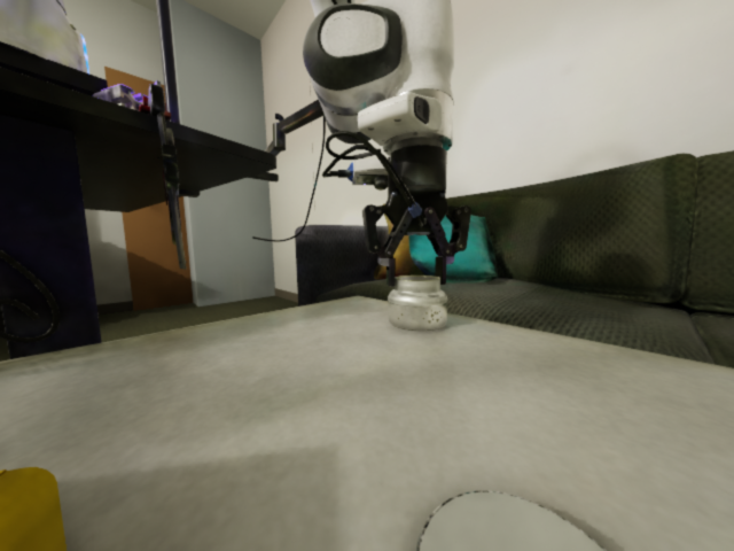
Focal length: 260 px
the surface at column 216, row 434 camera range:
148 mm.
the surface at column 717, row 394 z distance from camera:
178 mm.
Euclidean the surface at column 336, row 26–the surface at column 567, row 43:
1157 mm.
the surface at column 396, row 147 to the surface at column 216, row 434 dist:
326 mm.
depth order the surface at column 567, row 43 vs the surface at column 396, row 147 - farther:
The surface at column 567, row 43.
